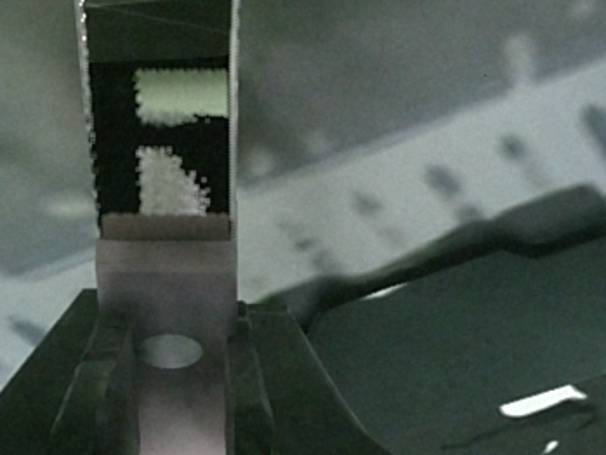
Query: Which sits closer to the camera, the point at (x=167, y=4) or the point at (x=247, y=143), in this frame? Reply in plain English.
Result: The point at (x=167, y=4) is in front.
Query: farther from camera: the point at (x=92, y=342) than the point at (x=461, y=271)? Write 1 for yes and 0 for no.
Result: 0
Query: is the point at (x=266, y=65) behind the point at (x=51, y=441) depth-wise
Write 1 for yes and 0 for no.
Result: 1
